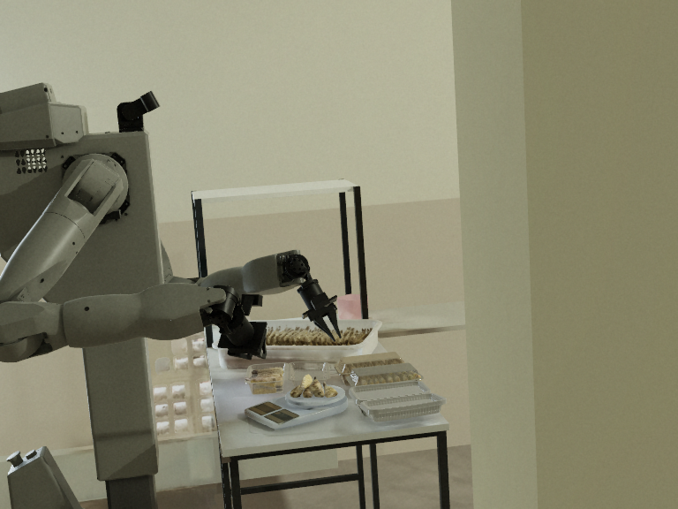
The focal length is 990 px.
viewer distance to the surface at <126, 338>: 2.0 m.
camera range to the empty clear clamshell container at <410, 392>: 2.4 m.
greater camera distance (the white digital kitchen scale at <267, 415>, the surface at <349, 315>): The surface at <349, 315>.
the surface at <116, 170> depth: 2.4 m.
